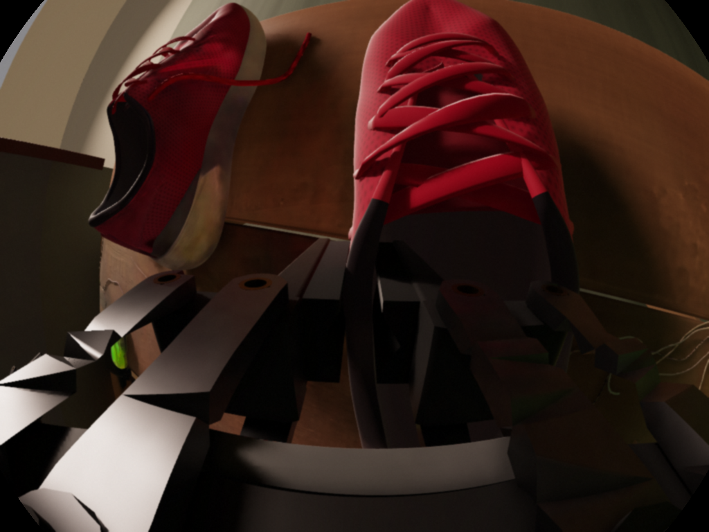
Which way must you shift to be aligned with the red sneaker at [192, 124]: left or right? Answer in a sentence.
Answer: Relative to the end effector, the red sneaker at [192, 124] falls on the left.
how far forward must the claw go to be level with the red sneaker at [192, 124]
Answer in a sentence.
Answer: In the gripper's forward direction, the gap from the tips to the red sneaker at [192, 124] measures 0.101 m.
